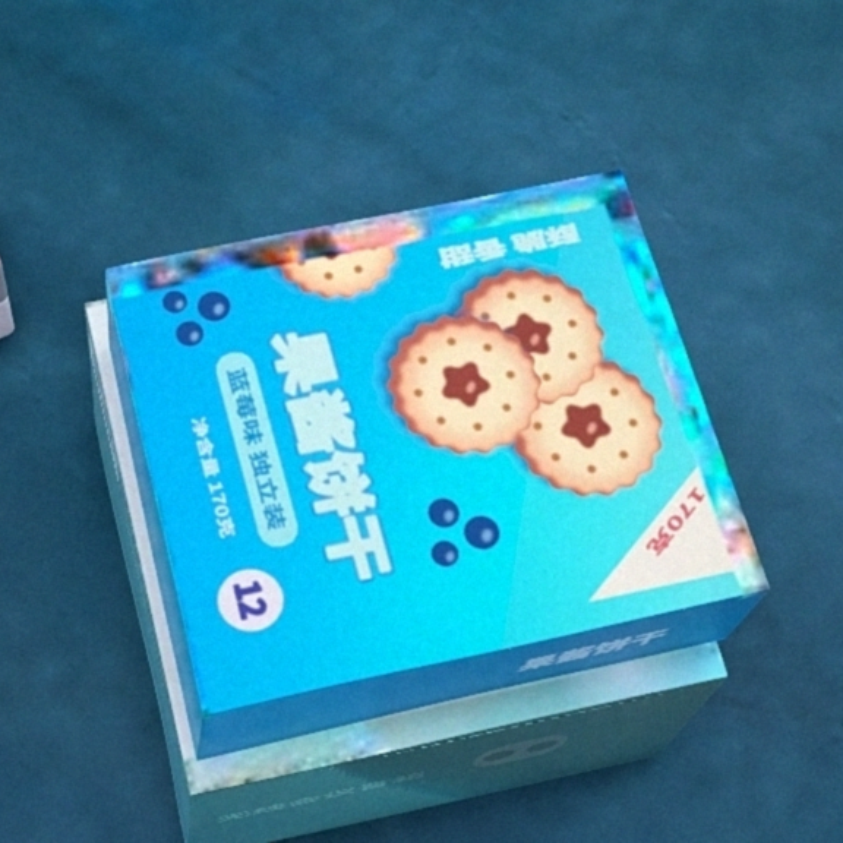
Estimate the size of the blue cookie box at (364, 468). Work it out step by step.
Actual size ≈ 16.4 cm
Edges: (143, 516), (702, 396)
Size in the image = √((702 − 143)² + (516 − 396)²) = 572 px
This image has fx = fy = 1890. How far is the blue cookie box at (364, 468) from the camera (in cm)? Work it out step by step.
Distance from the camera = focal length × actual size ÷ size in the image = 1890 × 16.4 ÷ 572 = 54.2 cm
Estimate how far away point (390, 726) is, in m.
0.549
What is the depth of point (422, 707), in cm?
55.1
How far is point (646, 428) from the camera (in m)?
0.540
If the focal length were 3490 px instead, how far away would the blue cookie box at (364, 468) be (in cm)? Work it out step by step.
Distance from the camera = focal length × actual size ÷ size in the image = 3490 × 16.4 ÷ 572 = 100.1 cm
